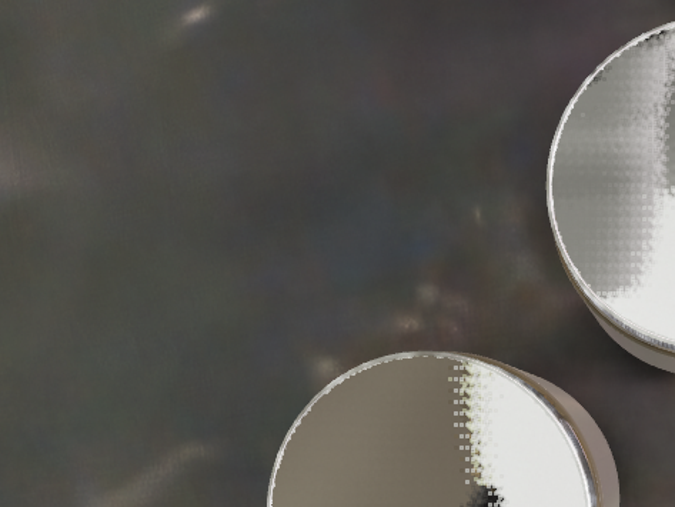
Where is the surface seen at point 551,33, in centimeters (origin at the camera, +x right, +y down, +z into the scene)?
(7.1, -7.3, 40.6)

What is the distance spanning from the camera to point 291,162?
424mm

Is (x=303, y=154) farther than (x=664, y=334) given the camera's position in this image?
Yes

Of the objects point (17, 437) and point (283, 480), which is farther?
point (17, 437)

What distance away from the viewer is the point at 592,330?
0.389m

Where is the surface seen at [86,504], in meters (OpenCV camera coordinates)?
(-0.089, 0.089, 0.426)

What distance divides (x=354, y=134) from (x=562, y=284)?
8.8 cm

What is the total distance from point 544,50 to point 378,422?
172 mm

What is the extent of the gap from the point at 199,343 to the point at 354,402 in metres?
0.146

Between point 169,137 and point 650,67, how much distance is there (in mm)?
206

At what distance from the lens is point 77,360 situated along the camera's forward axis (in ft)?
1.427

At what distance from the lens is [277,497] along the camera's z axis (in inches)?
11.42

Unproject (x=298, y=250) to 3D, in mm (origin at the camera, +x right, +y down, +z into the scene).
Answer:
(-13, -1, 419)

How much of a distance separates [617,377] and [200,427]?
14.3cm

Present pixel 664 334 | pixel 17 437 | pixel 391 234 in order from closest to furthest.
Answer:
pixel 664 334, pixel 391 234, pixel 17 437

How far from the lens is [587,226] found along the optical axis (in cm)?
27.9

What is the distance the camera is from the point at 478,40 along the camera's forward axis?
0.412 meters

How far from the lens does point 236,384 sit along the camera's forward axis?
418 millimetres

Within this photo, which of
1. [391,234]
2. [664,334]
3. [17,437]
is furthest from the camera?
[17,437]

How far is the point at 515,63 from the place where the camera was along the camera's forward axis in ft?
1.337

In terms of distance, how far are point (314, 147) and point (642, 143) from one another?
16.4 centimetres

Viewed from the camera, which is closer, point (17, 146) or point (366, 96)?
point (366, 96)

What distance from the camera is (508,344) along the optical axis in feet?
1.296
